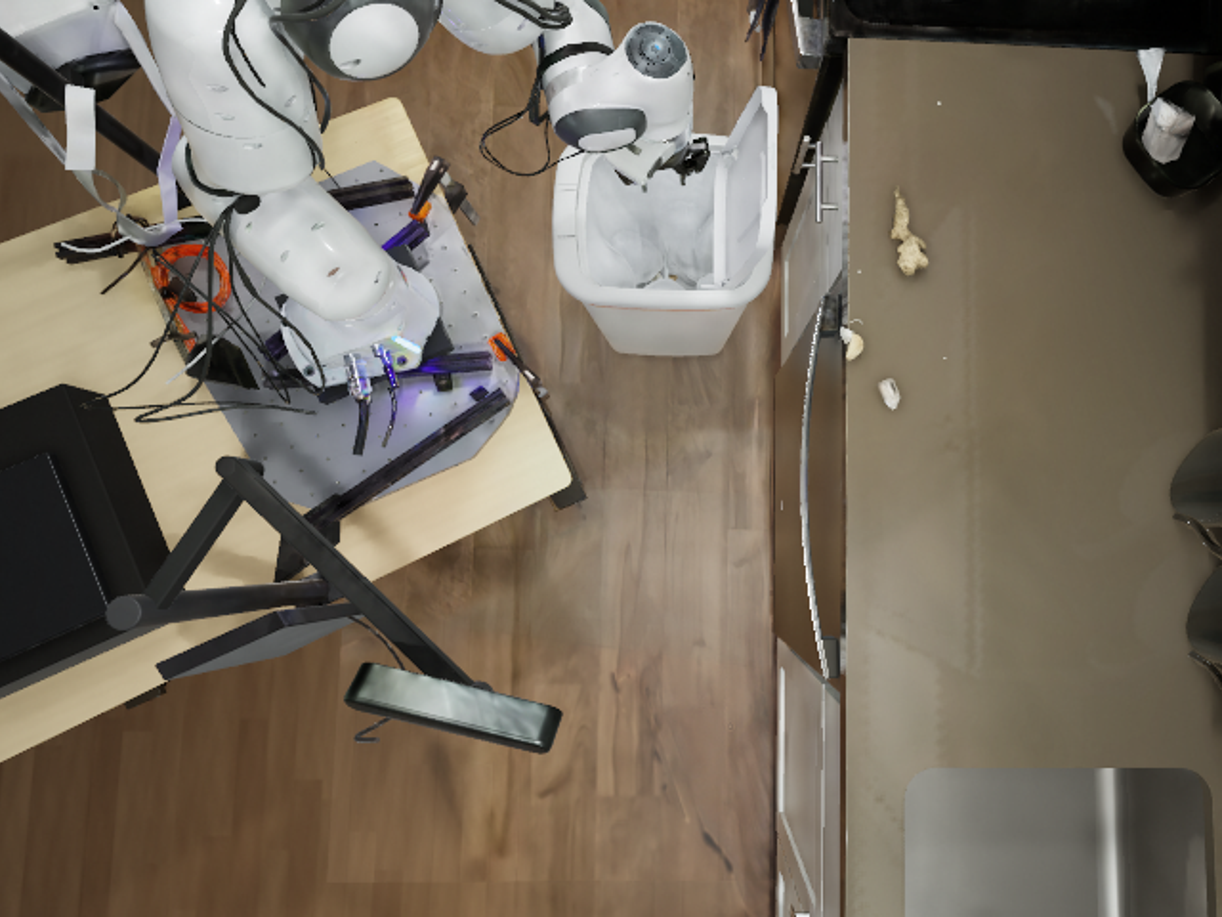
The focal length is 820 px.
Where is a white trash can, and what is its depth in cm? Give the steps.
Pixel: (690, 329)
Edges: (599, 328), (732, 330)
Span in the image = √((732 - 599)² + (330 - 328)²) = 133 px
True span ≈ 27.9 cm
Depth = focal length · true span / span in the image = 820 · 27.9 / 133 = 172.0 cm
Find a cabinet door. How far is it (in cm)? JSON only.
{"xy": [795, 782], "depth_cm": 159.6}
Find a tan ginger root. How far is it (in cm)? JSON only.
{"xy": [917, 258], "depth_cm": 110.4}
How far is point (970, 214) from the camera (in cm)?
113.8
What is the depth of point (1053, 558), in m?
1.10
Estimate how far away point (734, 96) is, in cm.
209.3
